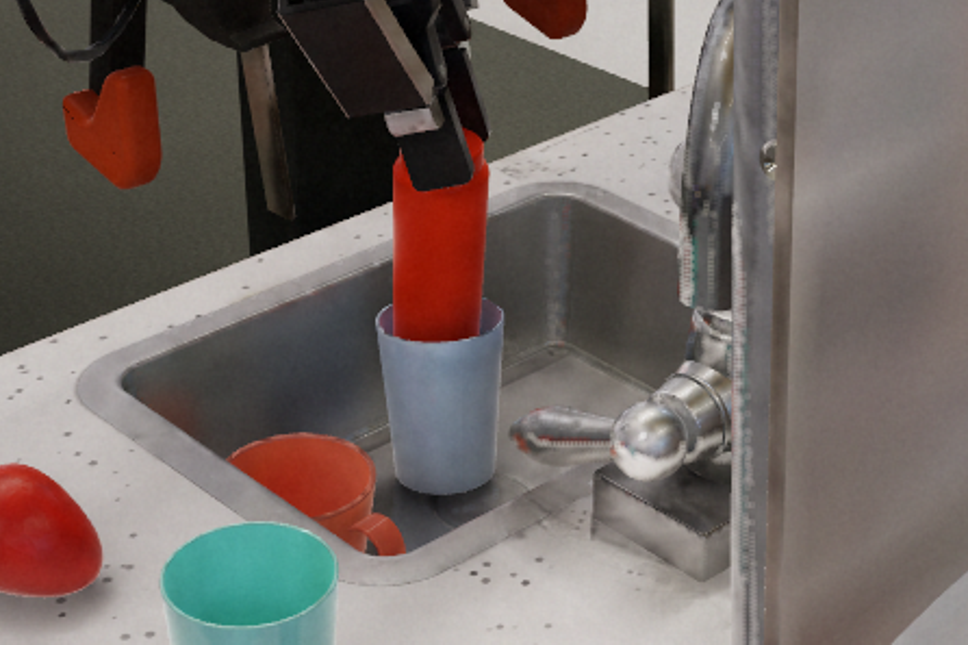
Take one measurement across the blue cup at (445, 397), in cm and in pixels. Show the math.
True span: about 4.2 cm
Opposite edges: (386, 401), (498, 394)
Span in the image = sqrt((498 - 386)^2 + (401 - 394)^2) = 112 px
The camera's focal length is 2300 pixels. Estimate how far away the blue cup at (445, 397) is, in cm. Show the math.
Depth = focal length * true span / span in the image = 2300 * 4.2 / 112 = 86.2 cm
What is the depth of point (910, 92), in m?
0.510
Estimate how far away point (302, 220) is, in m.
1.168
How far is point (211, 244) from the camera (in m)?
2.108
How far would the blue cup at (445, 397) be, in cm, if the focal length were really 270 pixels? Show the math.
Depth = focal length * true span / span in the image = 270 * 4.2 / 112 = 10.1 cm
